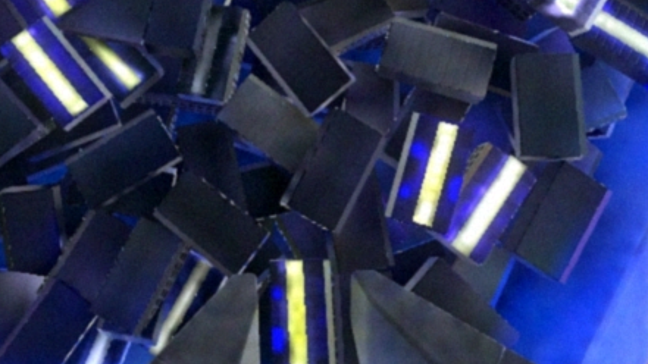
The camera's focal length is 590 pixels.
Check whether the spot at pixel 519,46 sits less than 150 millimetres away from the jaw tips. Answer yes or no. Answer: Yes
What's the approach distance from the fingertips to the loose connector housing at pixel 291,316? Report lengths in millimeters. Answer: 6
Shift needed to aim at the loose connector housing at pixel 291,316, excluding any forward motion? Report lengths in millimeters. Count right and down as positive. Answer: (-2, 7)
